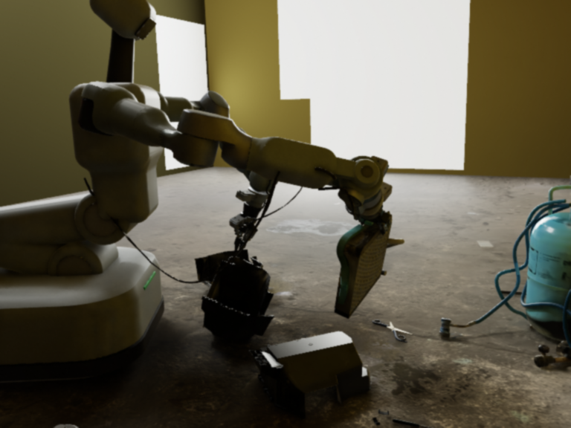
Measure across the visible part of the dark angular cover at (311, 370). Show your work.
Physical size ≈ 25.7 cm
Edge pixels: (263, 389), (357, 353)
Apparent size = √((357 - 263)² + (389 - 353)²) = 101 px
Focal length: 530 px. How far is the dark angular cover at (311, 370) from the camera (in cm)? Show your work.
Distance from the camera = focal length · physical size / apparent size = 530 · 25.7 / 101 = 134.9 cm
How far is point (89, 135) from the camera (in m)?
1.391
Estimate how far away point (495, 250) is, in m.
2.665
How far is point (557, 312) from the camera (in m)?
1.553
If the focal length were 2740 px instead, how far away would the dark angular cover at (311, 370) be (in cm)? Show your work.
Distance from the camera = focal length · physical size / apparent size = 2740 · 25.7 / 101 = 697.2 cm
